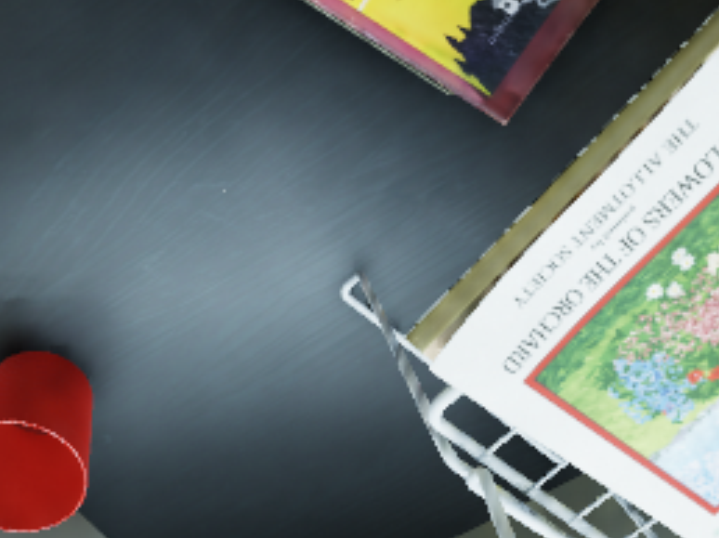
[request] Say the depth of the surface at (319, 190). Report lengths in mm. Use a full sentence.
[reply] The surface at (319, 190) has a depth from the camera of 449 mm.
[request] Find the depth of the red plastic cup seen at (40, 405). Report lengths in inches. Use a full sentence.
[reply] The z-distance from the camera to the red plastic cup seen at (40, 405) is 15.7 in.
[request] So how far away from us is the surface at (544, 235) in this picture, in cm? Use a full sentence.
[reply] The camera sees the surface at (544, 235) at a depth of 25.1 cm.
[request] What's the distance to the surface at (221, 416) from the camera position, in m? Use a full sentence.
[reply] Measured from the camera, the surface at (221, 416) is 0.499 m away.
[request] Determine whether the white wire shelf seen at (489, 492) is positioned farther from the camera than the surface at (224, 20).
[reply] no
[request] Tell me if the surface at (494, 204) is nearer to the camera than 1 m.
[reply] yes
